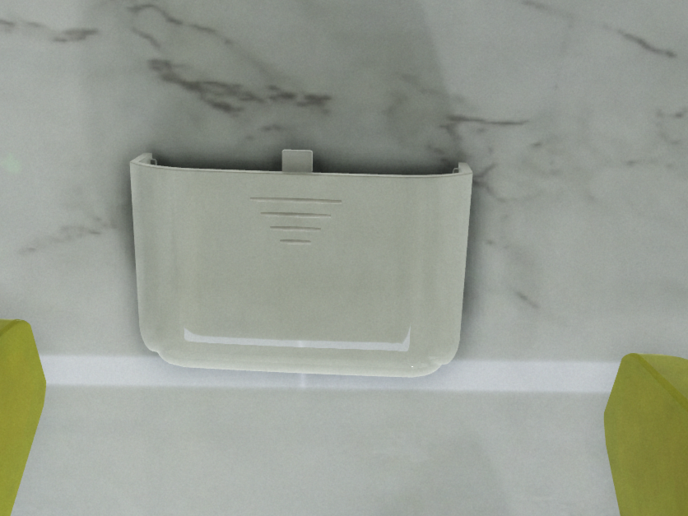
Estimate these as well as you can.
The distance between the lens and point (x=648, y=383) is 88 mm.
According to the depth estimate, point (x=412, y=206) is 114 mm from the camera.
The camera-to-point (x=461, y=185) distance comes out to 116 mm.
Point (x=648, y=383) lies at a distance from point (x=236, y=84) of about 76 mm.
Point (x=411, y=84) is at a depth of 122 mm.
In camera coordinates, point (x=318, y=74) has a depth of 122 mm.
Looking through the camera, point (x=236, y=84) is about 123 mm away.
